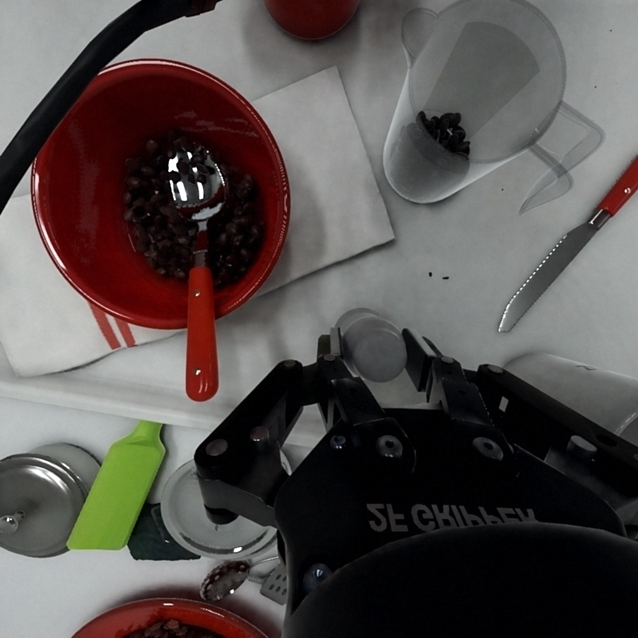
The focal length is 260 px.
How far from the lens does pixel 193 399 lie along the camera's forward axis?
14.3 centimetres

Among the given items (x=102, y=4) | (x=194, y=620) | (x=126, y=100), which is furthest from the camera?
(x=194, y=620)

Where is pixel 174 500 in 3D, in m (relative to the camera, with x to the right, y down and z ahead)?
(-0.117, 0.147, 0.210)

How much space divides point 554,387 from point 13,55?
490 mm

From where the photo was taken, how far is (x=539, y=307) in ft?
0.750

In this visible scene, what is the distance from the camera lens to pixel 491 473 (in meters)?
0.062

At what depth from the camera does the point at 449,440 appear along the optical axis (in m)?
0.080

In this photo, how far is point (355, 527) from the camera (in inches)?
2.27

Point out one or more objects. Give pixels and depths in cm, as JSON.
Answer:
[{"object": "red handled spoon", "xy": [202, 337], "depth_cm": 15.4}, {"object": "small grey shaker", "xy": [362, 354], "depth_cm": 13.4}, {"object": "red handled knife", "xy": [550, 269], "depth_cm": 22.1}, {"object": "clear plastic measuring cup", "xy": [451, 65], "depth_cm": 16.6}]

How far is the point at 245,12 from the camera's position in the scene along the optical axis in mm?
205

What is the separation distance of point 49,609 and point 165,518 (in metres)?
0.221

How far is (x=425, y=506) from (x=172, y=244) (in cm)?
23.3

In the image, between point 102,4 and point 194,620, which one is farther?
point 194,620

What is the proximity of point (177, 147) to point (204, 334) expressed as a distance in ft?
0.484

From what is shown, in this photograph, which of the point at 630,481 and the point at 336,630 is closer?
the point at 336,630

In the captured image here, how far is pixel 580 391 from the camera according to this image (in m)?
0.167

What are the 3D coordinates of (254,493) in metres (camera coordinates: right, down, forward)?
(-0.017, 0.046, 0.069)

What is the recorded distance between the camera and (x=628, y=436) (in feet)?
0.629
